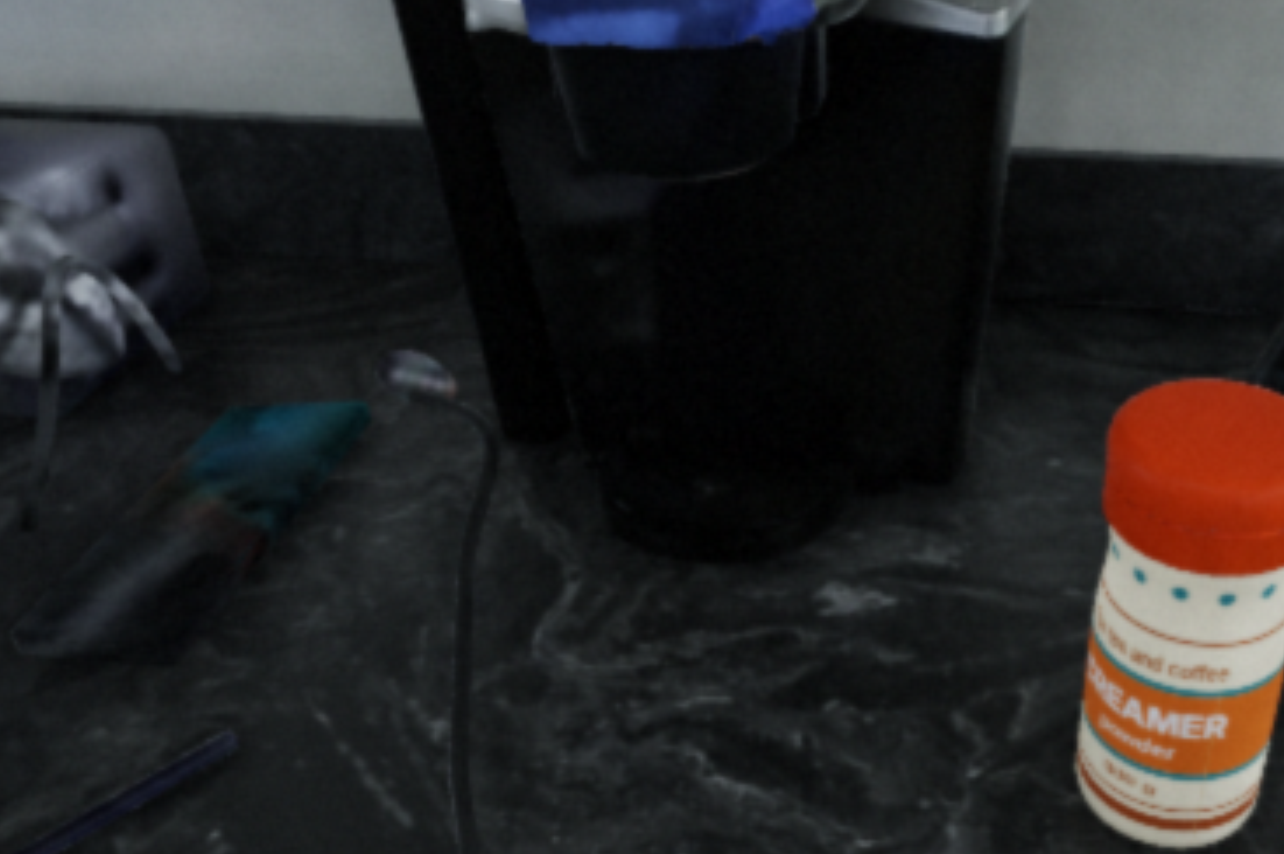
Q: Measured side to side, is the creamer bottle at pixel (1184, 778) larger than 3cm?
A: Yes
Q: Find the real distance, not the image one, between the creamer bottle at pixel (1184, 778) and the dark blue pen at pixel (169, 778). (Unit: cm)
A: 40.4
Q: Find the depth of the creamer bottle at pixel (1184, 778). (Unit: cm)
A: 50.8
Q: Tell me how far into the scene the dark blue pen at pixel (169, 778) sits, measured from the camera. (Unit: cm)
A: 56.9
